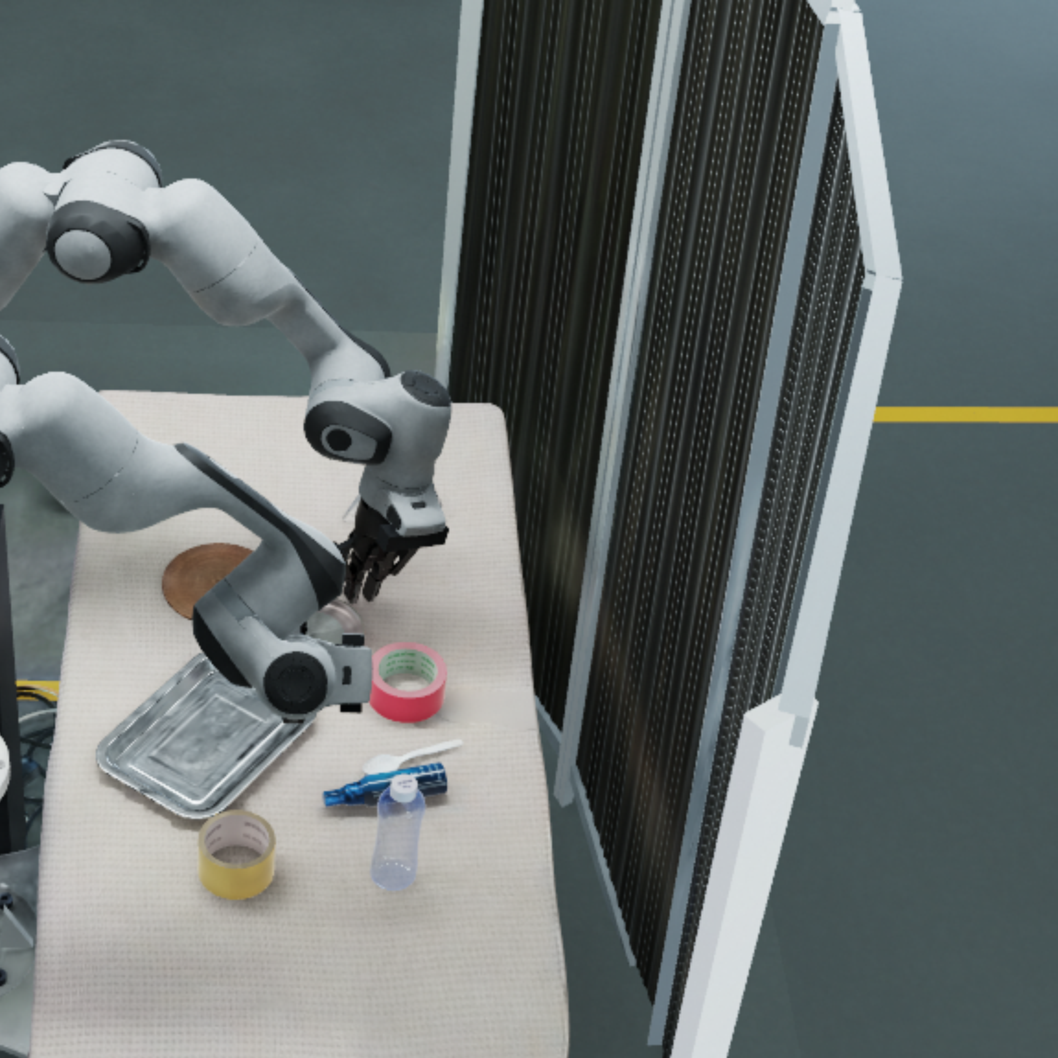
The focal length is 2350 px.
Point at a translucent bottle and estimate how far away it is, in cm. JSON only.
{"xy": [400, 830], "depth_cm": 273.6}
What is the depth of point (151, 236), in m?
2.770
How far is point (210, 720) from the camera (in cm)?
298.7
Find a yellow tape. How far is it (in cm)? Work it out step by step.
Location: (256, 828)
Edge pixels: (234, 899), (239, 809)
Size in pixels = √((239 - 234)² + (899 - 809)²) = 90 px
Actual size ≈ 10.7 cm
Depth = focal length · actual size / size in pixels = 2350 · 10.7 / 90 = 279.4 cm
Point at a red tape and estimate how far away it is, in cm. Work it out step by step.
Location: (422, 667)
Edge pixels: (404, 723), (411, 642)
Size in pixels = √((411 - 404)² + (723 - 642)²) = 81 px
Actual size ≈ 11.1 cm
Depth = focal length · actual size / size in pixels = 2350 · 11.1 / 81 = 322.0 cm
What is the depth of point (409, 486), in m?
2.969
